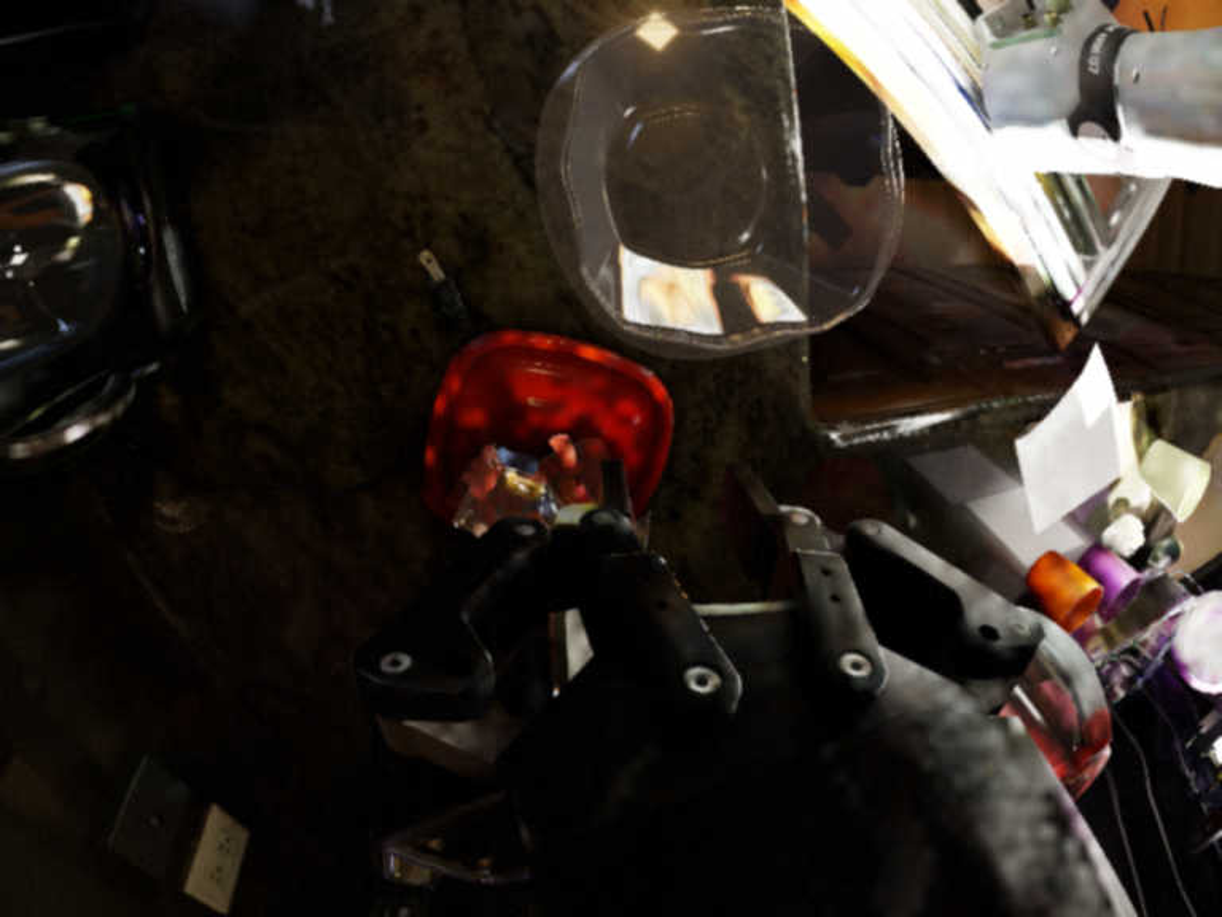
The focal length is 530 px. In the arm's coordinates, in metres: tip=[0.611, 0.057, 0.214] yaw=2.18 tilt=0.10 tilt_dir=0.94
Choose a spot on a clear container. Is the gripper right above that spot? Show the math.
Clear container: at (723, 139)
Where the gripper would land: (619, 340)
Error right in the image: about 0.053 m
Error up in the image: about 0.130 m
Image right, in the arm's axes = (cos(yaw), sin(yaw)) = (cos(2.18), sin(2.18)) = (-0.572, 0.820)
Image up, in the arm's axes = (-sin(yaw), cos(yaw)) = (-0.820, -0.572)
Move = error right * image right + error up * image up = 0.053 * (-0.572, 0.820) + 0.130 * (-0.820, -0.572) = (-0.137, -0.031) m
Goal = tip + move = (0.611, 0.057) + (-0.137, -0.031) = (0.474, 0.026) m
Length of the move = sqrt((-0.137)^2 + (-0.031)^2) = 0.140 m
Lined up (within 0.02 m)? 0.140 >= 0.02, so no
